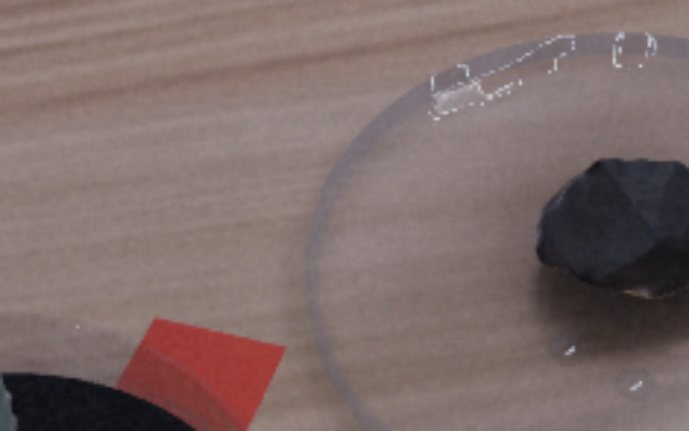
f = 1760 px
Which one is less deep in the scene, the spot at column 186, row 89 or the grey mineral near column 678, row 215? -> the grey mineral near column 678, row 215
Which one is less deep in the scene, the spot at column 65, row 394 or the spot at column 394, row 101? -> the spot at column 65, row 394
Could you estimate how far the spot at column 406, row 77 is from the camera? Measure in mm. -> 287 millimetres
